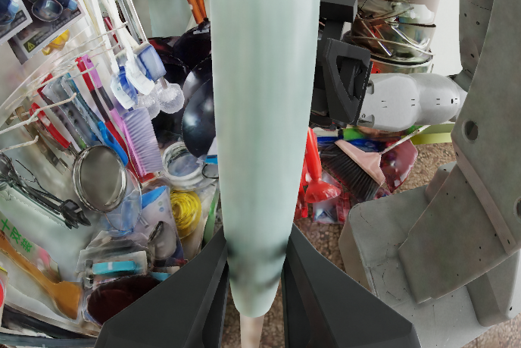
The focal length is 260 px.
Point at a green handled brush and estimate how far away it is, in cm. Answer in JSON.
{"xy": [285, 11], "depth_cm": 4.5}
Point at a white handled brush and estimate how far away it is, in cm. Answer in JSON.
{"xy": [127, 98], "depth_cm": 63.2}
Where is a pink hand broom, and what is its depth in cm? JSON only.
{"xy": [127, 123], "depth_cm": 67.8}
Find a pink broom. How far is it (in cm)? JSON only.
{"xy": [363, 175], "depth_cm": 90.0}
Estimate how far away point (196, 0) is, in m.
0.83
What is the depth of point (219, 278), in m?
0.08
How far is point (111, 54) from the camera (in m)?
0.56
